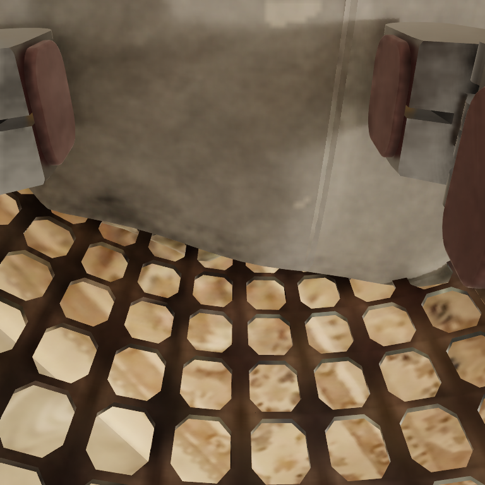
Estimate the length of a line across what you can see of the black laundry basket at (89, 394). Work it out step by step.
True span ≈ 18.0 cm
Edges: (18, 337), (471, 337)
Span in the image = 471 − 18 = 453 px
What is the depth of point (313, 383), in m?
0.188
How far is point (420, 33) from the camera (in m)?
0.118
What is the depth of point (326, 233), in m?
0.209
